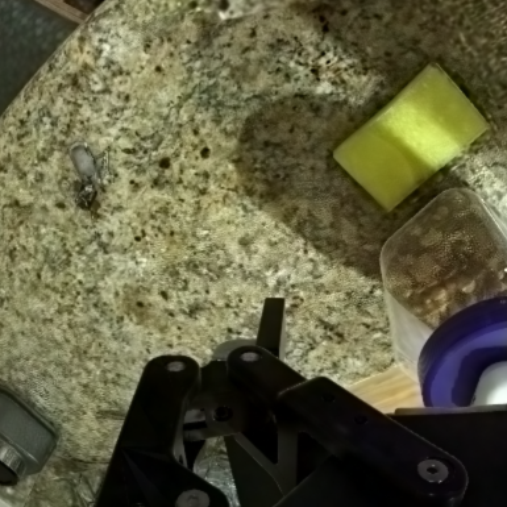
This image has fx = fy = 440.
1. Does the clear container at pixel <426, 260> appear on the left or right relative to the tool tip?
right
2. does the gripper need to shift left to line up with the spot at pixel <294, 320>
yes
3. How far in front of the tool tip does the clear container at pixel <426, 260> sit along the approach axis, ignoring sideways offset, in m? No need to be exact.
0.16 meters
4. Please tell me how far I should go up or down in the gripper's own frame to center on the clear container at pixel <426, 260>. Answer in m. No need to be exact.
down by 0.04 meters
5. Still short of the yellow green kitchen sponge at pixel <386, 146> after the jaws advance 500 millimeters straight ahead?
no
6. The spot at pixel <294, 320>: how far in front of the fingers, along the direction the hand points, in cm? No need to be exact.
27 centimeters
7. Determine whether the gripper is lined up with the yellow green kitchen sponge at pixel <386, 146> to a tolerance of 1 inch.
no
